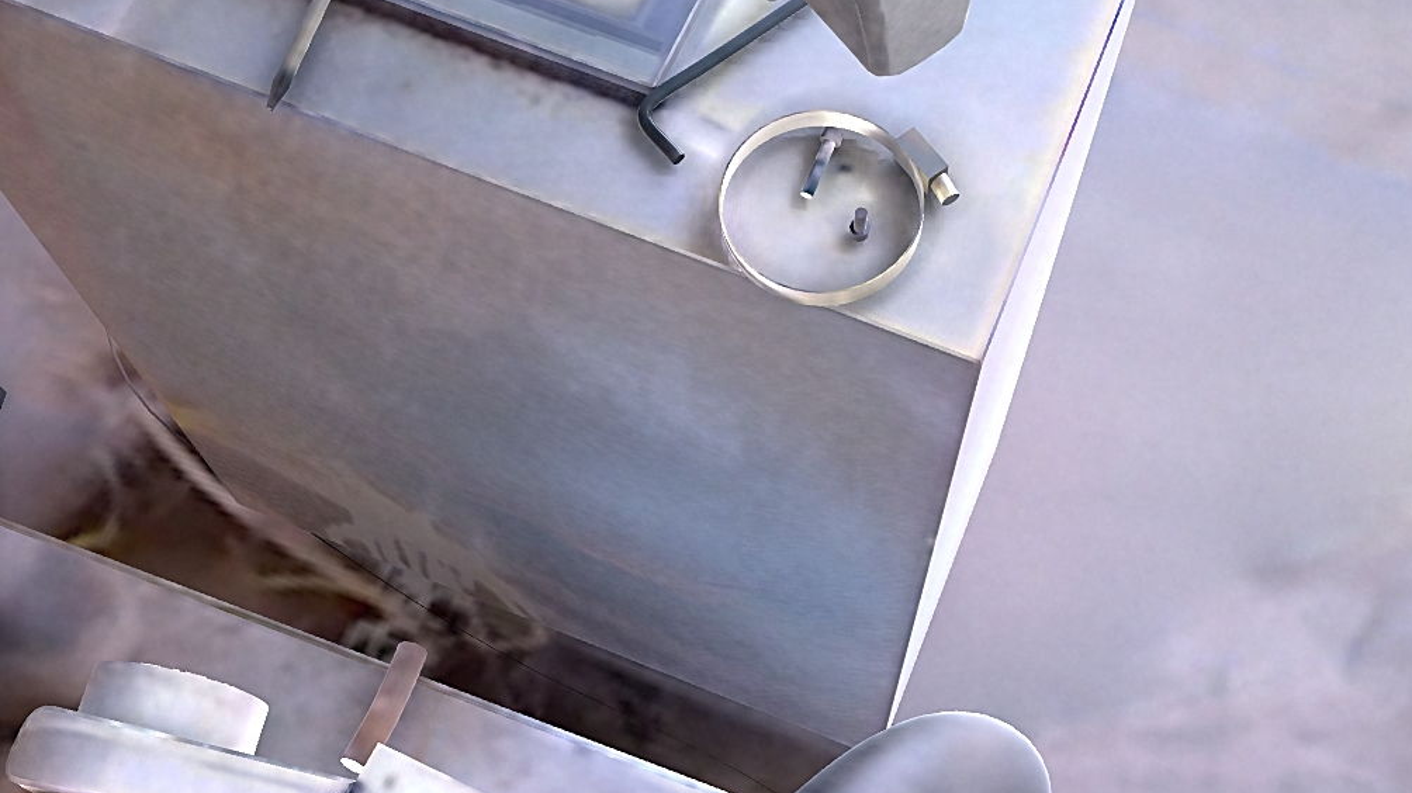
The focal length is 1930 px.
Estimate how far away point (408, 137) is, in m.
0.76
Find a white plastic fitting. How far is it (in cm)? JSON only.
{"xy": [153, 726], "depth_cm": 75.9}
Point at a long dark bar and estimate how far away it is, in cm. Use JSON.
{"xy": [647, 125], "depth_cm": 76.1}
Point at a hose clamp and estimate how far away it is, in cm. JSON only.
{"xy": [906, 146], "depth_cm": 75.5}
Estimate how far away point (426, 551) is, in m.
1.35
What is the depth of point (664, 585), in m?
1.19
